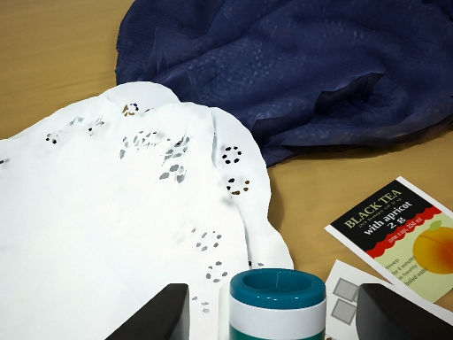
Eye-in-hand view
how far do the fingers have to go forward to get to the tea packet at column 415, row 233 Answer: About 13.0 cm.
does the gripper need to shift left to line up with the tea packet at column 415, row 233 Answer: No.
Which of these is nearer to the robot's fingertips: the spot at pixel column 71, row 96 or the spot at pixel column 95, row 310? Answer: The spot at pixel column 95, row 310.
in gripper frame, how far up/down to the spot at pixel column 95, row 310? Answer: Down: 7.1 cm.
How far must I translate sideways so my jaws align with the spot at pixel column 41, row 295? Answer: Left: 10.0 cm.
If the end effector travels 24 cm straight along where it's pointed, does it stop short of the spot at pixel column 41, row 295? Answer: No.
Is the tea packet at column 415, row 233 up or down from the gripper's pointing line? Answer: Down.
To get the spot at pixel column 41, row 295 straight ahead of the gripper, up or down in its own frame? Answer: Down.
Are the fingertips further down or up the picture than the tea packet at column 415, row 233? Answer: Down.
